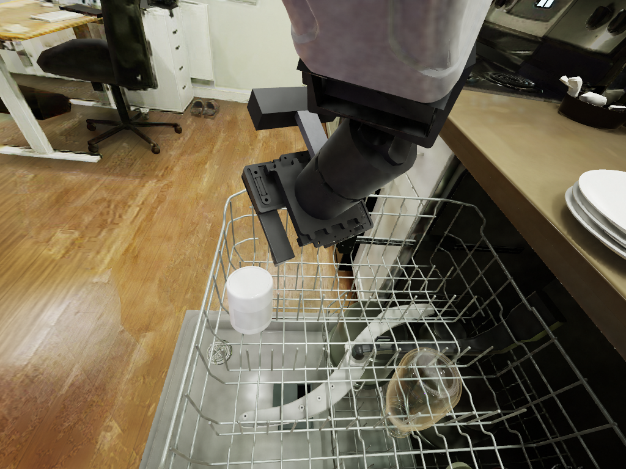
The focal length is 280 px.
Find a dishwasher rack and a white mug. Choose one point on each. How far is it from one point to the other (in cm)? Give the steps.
Dishwasher rack: pixel (544, 314), depth ≈ 45.0 cm
White mug: pixel (253, 295), depth ≈ 45.1 cm
Difference in the image plane ≈ 47.6 cm
Depth difference = 45.1 - 45.0 = 0.1 cm
Straight-line distance = √(difference in the image plane² + depth difference²) = √(47.6² + 0.1²) = 47.6 cm
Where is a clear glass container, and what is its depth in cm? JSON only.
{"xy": [421, 399], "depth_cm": 33.4}
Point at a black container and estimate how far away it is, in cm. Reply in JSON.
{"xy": [584, 105], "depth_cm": 67.5}
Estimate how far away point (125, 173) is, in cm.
175.5
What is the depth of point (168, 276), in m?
1.26
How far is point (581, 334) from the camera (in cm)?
81.5
